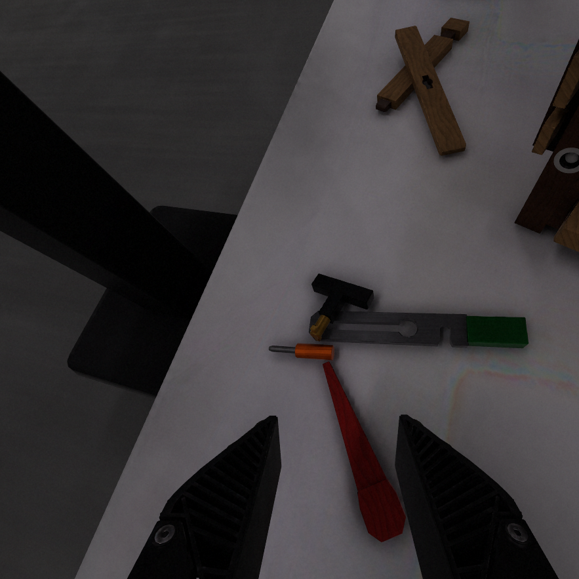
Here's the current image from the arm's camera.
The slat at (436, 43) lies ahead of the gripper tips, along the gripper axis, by 29.2 cm.
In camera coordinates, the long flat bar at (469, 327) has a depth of 20.0 cm.
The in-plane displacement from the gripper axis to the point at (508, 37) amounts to 17.5 cm right and 23.9 cm up.
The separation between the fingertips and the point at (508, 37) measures 41.6 cm.
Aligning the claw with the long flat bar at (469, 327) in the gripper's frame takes 8.5 cm right and 1.2 cm up.
